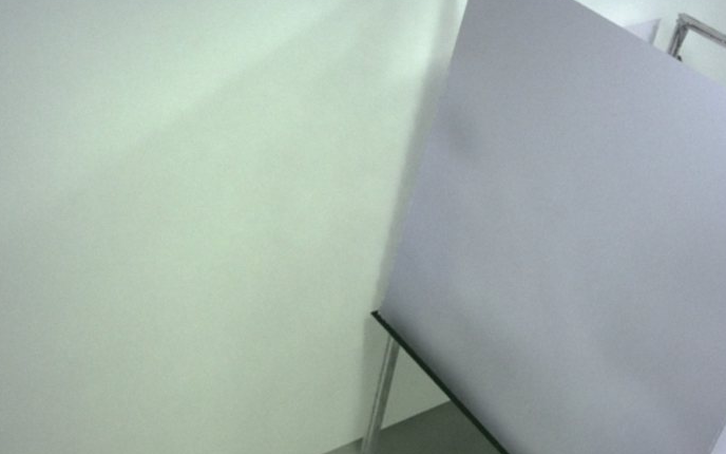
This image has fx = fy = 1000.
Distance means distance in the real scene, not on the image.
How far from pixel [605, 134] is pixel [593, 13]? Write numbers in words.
one foot
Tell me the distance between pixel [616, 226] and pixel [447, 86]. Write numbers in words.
two feet
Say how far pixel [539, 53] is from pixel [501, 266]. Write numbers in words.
two feet
